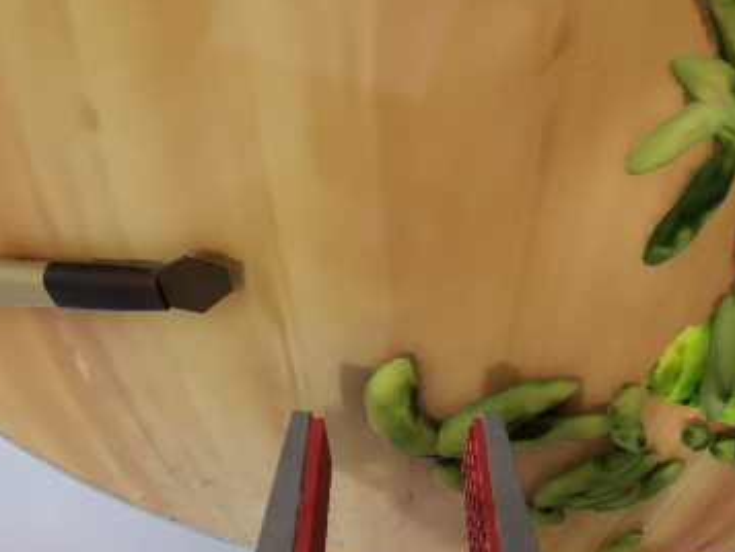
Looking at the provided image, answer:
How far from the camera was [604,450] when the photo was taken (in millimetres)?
167

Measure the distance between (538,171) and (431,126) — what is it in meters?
0.03

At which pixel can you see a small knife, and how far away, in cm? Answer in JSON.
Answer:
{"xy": [116, 293], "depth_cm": 11.7}

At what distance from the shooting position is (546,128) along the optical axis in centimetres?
9.8

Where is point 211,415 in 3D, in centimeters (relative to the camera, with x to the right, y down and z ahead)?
(-5.4, 4.7, 16.1)

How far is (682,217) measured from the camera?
0.10 meters

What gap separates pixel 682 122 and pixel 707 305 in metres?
0.07

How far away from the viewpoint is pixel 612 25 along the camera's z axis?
8.4 centimetres

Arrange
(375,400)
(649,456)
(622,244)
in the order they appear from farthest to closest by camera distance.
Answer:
(649,456) → (375,400) → (622,244)

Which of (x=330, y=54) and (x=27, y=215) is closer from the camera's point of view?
(x=330, y=54)

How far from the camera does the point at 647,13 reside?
0.08 metres

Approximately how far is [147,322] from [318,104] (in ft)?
0.27

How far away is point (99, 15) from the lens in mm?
86

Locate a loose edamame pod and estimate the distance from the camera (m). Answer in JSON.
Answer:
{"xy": [583, 472], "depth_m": 0.165}

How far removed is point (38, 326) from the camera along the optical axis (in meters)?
0.14

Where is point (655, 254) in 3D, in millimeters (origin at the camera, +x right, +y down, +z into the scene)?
(71, -6, 109)

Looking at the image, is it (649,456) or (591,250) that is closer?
(591,250)

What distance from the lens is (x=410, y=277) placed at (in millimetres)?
123

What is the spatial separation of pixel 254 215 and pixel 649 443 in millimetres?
166
